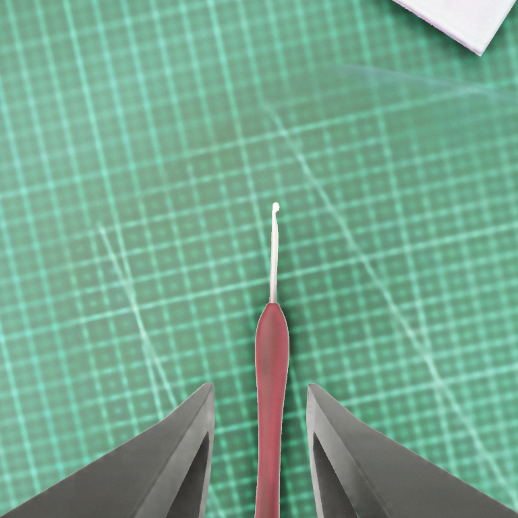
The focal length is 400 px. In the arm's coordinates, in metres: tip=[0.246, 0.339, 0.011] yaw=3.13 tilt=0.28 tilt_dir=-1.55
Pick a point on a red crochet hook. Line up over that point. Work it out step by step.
Red crochet hook: pixel (270, 333)
Going straight down, the gripper lands at: (260, 386)
Error right in the image ≈ 0.003 m
Error up in the image ≈ 0.019 m
Image right, in the arm's axes = (cos(yaw), sin(yaw)) = (cos(3.13), sin(3.13)) = (-1.000, 0.012)
Image up, in the arm's axes = (-sin(yaw), cos(yaw)) = (-0.012, -1.000)
Move = error right × image right + error up × image up = 0.003 × (-1.000, 0.012) + 0.019 × (-0.012, -1.000) = (-0.003, -0.019) m
Target = tip + move = (0.246, 0.339) + (-0.003, -0.019) = (0.243, 0.320) m
Distance to move = √((-0.003)² + (-0.019)²) = 0.019 m
Lined up before moving (within 0.02 m)? 0.019 < 0.02, so yes
